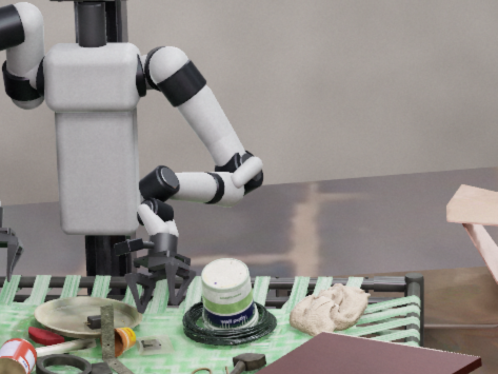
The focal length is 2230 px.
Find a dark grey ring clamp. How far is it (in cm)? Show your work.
Location: (93, 371)
Endpoints: (36, 369), (110, 369)
Apparent size = 110 - 36 = 74 px
Actual size ≈ 14.4 cm
Distance = focal length * actual size / apparent size = 2230 * 14.4 / 74 = 433.9 cm
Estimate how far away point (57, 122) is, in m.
4.732
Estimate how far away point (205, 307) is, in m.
4.470
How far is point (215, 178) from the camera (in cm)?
448.8
